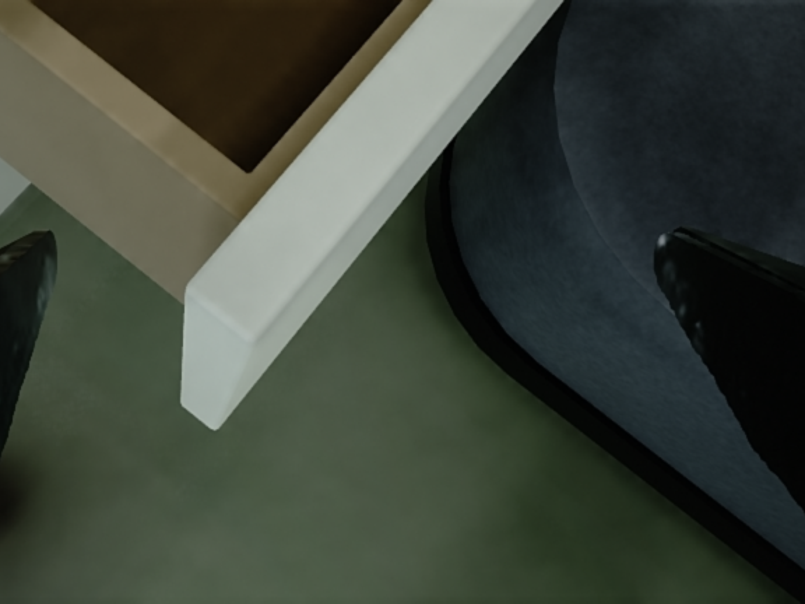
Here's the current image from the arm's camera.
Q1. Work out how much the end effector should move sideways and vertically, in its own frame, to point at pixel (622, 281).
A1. right by 17.5 centimetres, down by 16.5 centimetres

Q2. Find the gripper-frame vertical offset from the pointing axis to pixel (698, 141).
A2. down by 9.6 centimetres

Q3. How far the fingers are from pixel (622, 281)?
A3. ~39.2 centimetres

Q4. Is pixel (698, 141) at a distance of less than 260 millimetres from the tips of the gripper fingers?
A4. no

